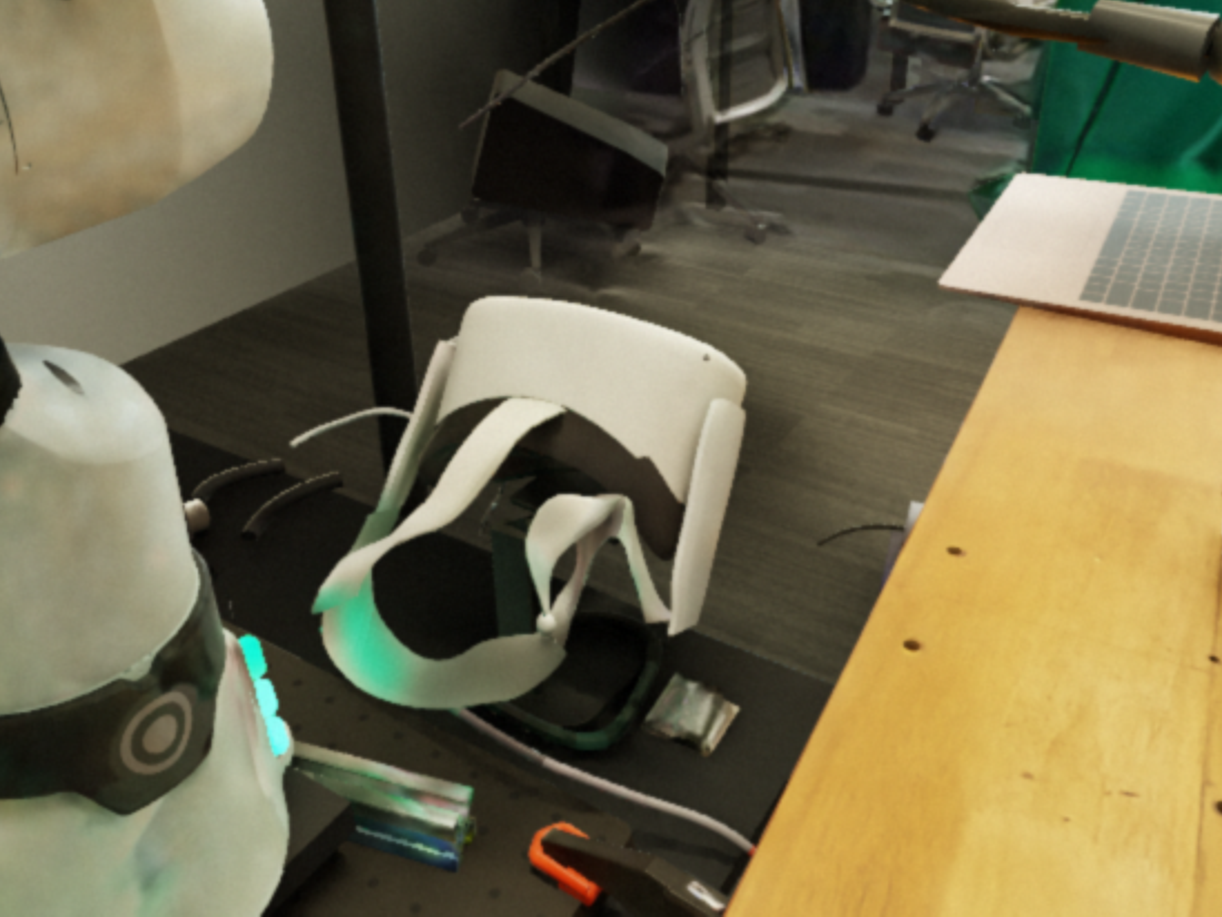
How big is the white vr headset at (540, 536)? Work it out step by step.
Real size: about 20.5 cm
Edges: (459, 707), (644, 322)
Apparent size = sqrt((644 - 459)^2 + (707 - 322)^2) = 427 px
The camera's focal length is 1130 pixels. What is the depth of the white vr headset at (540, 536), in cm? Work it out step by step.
Depth = focal length * real size / apparent size = 1130 * 20.5 / 427 = 54.3 cm
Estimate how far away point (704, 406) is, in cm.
56.3
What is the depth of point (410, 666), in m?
0.51
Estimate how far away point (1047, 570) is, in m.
0.56
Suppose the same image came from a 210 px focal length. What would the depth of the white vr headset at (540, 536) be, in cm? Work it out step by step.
Depth = focal length * real size / apparent size = 210 * 20.5 / 427 = 10.1 cm
